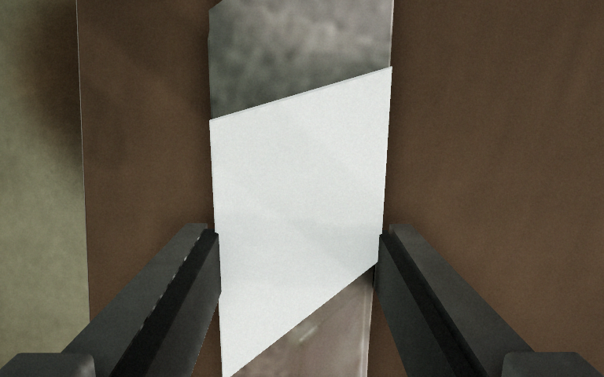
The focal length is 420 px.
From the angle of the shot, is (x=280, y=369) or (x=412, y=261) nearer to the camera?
(x=412, y=261)

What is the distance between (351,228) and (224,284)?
0.088 ft

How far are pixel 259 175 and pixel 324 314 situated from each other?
0.03m

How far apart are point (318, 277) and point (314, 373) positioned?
0.02 metres

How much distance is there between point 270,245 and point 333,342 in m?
0.03

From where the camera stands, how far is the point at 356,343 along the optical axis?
0.09m

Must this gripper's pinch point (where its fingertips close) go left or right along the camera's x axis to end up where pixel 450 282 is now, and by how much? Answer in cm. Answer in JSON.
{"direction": "right", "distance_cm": 2.1}

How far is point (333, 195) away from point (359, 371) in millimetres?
39

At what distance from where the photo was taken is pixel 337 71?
71 millimetres

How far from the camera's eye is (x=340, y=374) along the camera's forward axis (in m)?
0.09

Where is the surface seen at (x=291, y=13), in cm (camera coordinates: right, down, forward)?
(-0.2, -2.9, 6.8)

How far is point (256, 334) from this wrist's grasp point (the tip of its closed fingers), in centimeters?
1.8

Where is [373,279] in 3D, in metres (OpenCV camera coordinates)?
(0.014, 0.018, 0.081)

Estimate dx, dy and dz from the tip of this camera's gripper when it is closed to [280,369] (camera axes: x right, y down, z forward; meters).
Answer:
(-0.004, 0.024, 0.004)

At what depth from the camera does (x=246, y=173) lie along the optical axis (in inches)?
2.94

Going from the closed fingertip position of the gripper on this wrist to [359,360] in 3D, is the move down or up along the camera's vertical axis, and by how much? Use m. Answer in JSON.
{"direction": "down", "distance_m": 0.022}

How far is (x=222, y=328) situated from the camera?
0.08 meters

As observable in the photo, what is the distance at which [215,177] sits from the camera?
75mm

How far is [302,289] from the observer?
0.08 metres

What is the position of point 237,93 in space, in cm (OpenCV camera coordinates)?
(-1.1, -1.6, 7.2)

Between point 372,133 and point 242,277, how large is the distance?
36 mm

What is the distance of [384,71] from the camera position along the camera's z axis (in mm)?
70

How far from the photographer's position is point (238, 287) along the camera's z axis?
80mm
